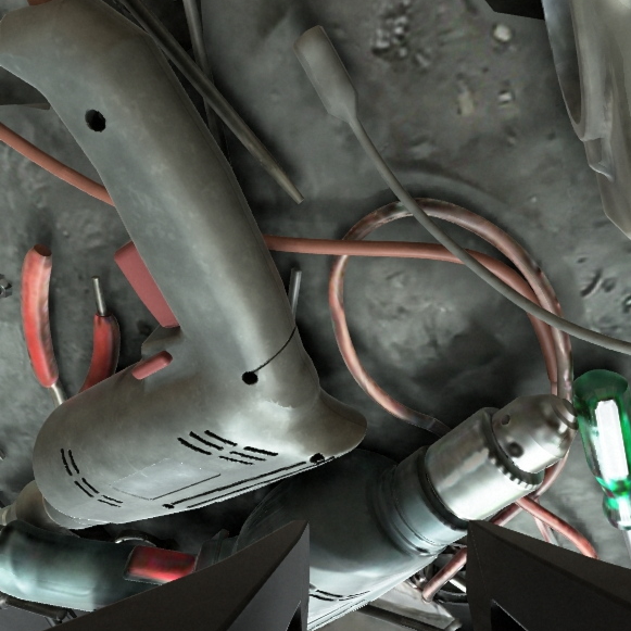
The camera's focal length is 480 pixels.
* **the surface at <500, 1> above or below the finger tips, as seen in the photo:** Above
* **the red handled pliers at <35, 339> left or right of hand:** Left
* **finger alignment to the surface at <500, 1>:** Right by 0.05 metres, up by 0.15 metres
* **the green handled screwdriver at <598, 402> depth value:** 0.19 metres
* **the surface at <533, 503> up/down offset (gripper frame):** Down by 0.06 metres
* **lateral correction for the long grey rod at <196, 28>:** Left
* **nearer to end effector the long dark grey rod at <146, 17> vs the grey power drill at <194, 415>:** The grey power drill
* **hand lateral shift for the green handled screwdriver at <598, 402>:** Right by 0.09 metres
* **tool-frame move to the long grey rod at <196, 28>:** Left by 0.06 metres, up by 0.14 metres, forward by 0.12 metres
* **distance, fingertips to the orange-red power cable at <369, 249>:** 0.13 metres
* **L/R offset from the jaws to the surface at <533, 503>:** Right by 0.08 metres
